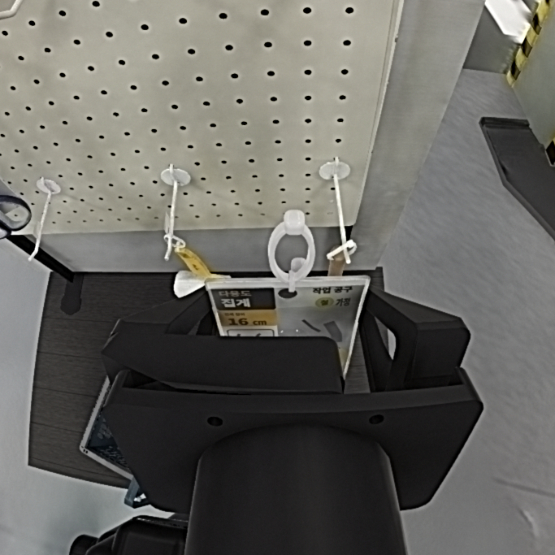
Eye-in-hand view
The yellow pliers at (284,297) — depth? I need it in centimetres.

17.1 cm, roughly.

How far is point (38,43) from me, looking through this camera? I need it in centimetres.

22.1 cm or so.

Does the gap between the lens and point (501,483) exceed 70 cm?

yep

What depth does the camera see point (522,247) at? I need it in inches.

I'd estimate 65.3 in.

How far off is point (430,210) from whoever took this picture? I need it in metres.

The depth is 1.756 m.

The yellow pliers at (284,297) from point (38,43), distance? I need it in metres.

I get 0.271 m.

